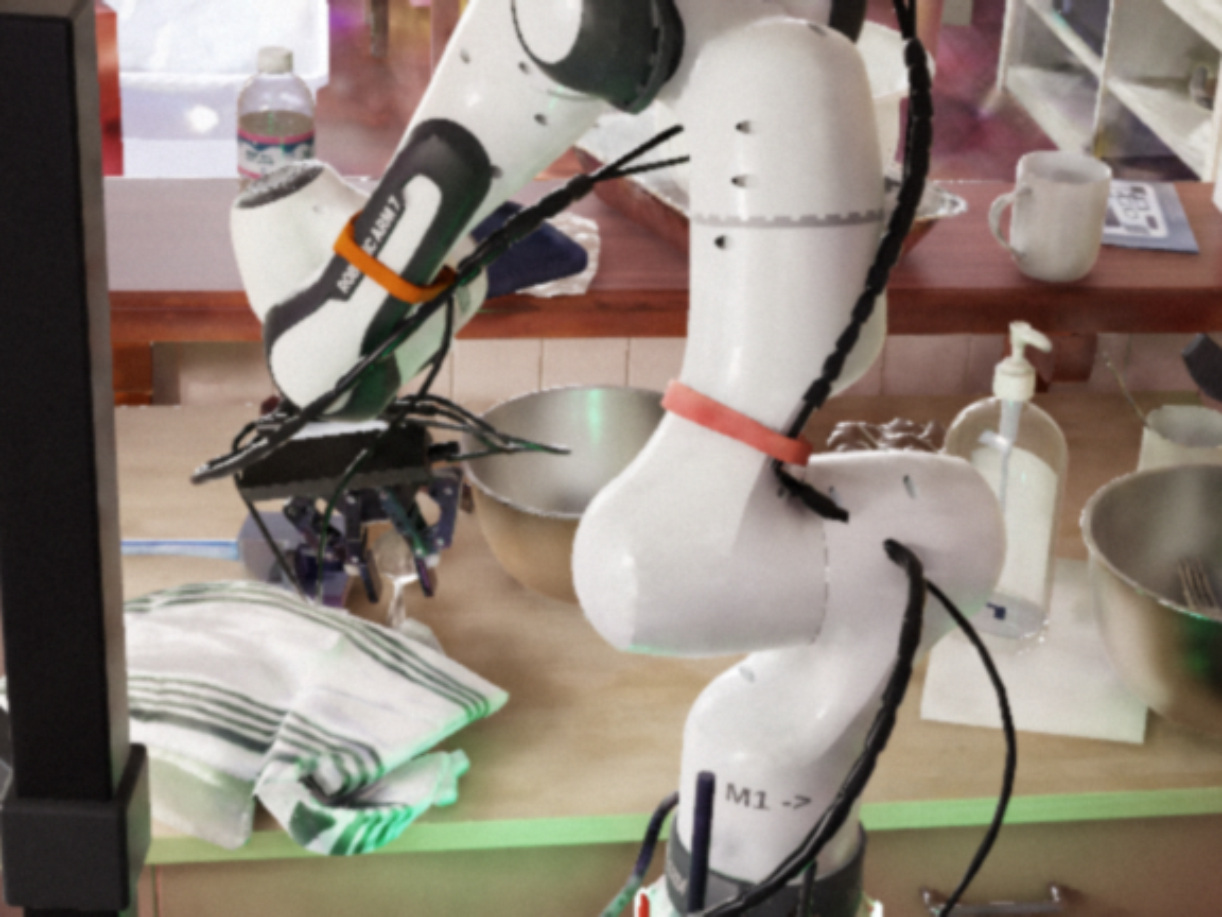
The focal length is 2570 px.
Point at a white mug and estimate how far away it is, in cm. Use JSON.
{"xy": [1066, 217], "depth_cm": 223.6}
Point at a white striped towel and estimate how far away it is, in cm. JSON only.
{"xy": [215, 710], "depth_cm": 177.4}
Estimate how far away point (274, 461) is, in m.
1.813
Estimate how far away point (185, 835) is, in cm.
172.8
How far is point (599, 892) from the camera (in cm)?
185.2
